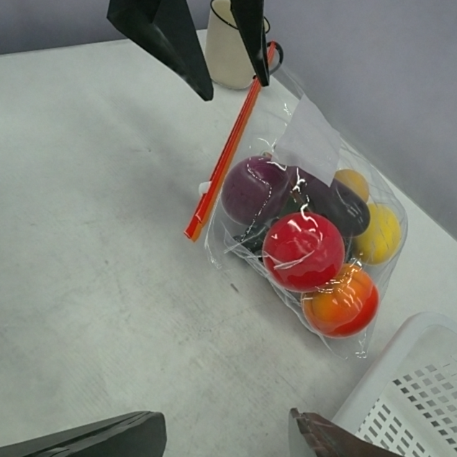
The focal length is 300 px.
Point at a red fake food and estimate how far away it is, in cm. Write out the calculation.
Pixel: (311, 277)
Edges: (292, 283), (335, 272)
Apparent span = √((335 − 292)² + (283 − 272)²) = 44 px
Physical span ≈ 3.9 cm
Depth = focal length × physical span / apparent span = 300 × 3.9 / 44 = 26.6 cm
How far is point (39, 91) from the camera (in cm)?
36.2
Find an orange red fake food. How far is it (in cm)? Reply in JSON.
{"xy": [365, 311], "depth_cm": 27.6}
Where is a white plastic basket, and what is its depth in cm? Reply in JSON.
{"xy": [429, 341], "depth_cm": 27.2}
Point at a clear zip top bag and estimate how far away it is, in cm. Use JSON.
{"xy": [330, 208], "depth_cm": 24.6}
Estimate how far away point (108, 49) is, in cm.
44.3
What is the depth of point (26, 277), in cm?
26.1
